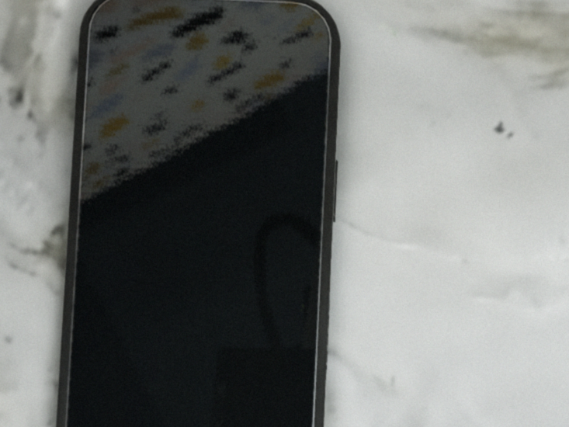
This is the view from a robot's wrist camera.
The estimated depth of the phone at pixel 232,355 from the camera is 19.6 cm.
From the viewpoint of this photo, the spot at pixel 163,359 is 19.7 cm away.
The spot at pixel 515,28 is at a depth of 20.7 cm.
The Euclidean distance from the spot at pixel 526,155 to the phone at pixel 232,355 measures 10.7 cm.
